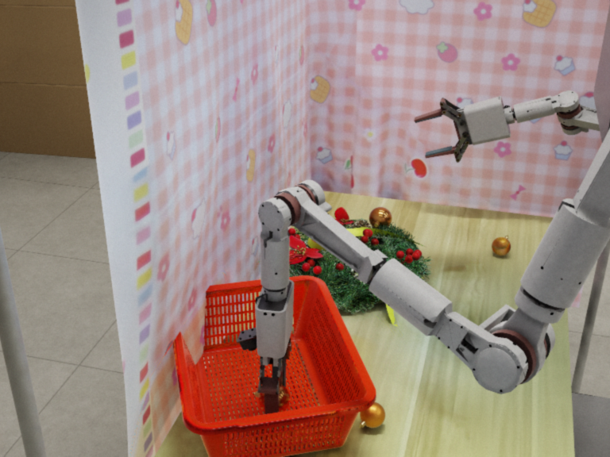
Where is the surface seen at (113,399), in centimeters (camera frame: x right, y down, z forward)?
(-57.8, 51.6, 239.0)

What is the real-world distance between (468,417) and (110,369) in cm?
155.2

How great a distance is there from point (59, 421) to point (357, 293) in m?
1.23

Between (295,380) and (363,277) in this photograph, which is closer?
(363,277)

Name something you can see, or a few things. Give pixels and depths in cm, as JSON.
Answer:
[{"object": "red plastic basket", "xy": [344, 383], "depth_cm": 121.3}]

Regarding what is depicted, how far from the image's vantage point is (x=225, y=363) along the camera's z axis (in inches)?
53.39

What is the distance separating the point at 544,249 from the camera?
0.93 m

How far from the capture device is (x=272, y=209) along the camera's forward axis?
1049 mm

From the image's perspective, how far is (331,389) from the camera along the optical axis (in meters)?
1.26

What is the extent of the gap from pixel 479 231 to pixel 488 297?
10.79 inches

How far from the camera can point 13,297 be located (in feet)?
2.86

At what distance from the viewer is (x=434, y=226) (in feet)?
5.91

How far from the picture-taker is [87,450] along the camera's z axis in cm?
220.3

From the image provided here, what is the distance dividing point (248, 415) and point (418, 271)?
1.591 ft

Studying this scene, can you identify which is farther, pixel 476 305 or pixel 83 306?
pixel 83 306

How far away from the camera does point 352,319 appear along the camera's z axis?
147.9 centimetres

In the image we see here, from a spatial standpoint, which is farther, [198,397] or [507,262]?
[507,262]

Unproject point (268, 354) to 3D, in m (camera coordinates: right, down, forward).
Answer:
(-0.052, 0.179, 1.124)
